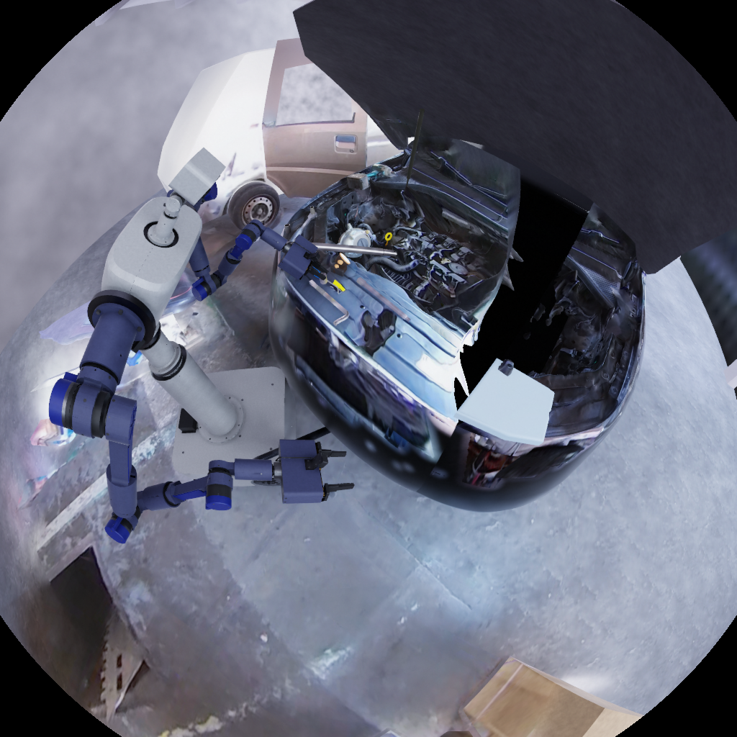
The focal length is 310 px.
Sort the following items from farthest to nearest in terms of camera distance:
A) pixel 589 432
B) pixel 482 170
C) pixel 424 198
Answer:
1. pixel 424 198
2. pixel 482 170
3. pixel 589 432

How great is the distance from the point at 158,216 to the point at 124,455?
21.18 inches

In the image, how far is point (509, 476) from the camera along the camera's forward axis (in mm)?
883

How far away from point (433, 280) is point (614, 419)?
0.87 metres

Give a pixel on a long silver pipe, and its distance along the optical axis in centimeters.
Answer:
(373, 250), 124.5 centimeters

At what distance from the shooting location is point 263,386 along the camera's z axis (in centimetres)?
144.2

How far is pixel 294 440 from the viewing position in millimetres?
678

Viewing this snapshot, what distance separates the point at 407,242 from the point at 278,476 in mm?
1141

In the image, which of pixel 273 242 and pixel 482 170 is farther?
pixel 482 170

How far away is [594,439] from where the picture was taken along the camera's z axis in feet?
2.59

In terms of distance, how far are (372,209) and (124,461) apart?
1588 millimetres

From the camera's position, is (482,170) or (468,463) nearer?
(468,463)

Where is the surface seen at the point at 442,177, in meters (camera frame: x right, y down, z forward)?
(0.377, -0.976, 1.321)

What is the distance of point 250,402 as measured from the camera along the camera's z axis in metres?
1.39

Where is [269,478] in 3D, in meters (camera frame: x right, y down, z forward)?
(-0.212, 0.236, 0.602)

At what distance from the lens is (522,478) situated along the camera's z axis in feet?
2.91

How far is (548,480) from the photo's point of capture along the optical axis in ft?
3.00

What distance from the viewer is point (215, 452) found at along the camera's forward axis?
4.102 feet
